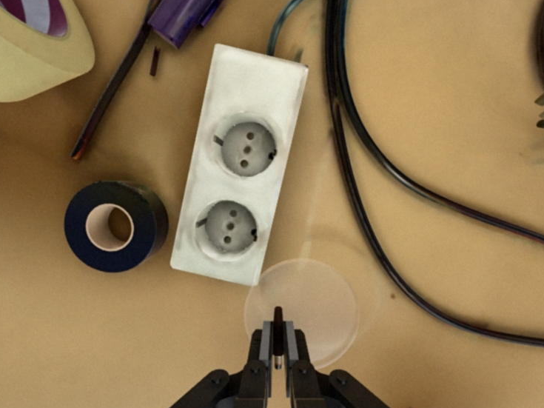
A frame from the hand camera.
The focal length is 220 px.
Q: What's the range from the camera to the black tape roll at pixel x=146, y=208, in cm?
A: Maybe 15.9 cm.
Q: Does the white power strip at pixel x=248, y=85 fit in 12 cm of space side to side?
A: Yep
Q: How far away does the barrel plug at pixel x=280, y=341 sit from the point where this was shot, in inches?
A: That's 5.9 in.
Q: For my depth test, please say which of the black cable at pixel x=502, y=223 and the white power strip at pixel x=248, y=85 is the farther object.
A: The black cable, it's more distant.
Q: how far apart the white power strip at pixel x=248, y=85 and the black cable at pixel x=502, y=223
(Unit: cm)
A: Roughly 21.4 cm in a straight line.
